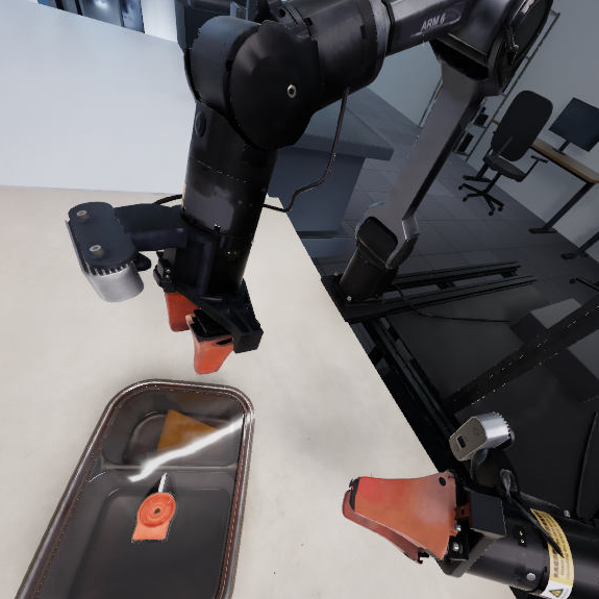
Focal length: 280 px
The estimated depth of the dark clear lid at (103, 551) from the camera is 23 centimeters.
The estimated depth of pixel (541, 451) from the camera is 45 centimeters.
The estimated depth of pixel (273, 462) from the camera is 35 centimeters.
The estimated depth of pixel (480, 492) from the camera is 20 centimeters.
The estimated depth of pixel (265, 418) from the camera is 39 centimeters.
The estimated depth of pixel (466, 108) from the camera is 33 centimeters.
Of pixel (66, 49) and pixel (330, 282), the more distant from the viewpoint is pixel (66, 49).
